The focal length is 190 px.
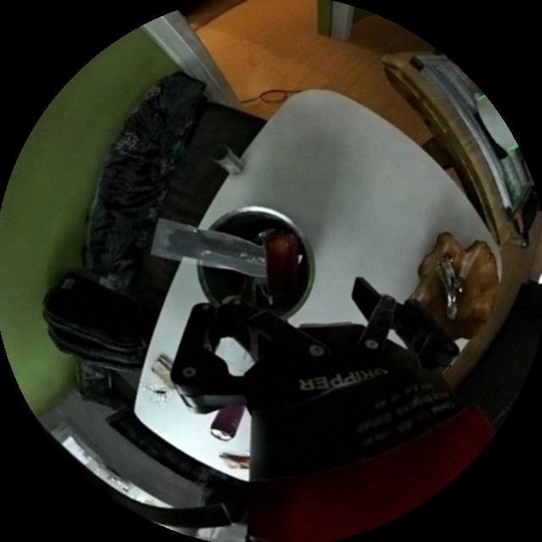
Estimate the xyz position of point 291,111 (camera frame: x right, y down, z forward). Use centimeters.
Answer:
(4.3, -33.2, 29.9)

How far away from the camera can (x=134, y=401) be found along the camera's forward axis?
95.0cm

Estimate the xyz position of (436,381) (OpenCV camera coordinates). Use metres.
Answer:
(0.044, 0.029, 0.031)

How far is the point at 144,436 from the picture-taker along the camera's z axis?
0.821 meters

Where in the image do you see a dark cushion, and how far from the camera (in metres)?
(104,255), 0.522 metres

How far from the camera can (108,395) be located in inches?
37.45

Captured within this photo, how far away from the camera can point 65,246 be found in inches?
18.10

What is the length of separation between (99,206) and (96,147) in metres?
0.226

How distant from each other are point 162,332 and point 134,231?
0.399 metres

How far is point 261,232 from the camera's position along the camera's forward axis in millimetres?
341

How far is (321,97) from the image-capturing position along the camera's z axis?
0.281 m

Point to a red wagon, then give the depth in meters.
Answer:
[284,251], 0.293 meters

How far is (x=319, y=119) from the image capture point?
11.58 inches

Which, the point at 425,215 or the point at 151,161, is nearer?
the point at 425,215

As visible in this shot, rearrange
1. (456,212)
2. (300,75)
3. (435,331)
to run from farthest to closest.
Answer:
1. (300,75)
2. (456,212)
3. (435,331)

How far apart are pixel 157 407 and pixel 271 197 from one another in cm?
86.2

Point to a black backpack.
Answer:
(103,323)

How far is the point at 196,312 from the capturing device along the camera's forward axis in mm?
98

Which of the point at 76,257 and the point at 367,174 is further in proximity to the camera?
the point at 76,257

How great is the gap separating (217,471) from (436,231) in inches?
72.81

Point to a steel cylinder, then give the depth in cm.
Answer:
[225, 153], 26.2 cm
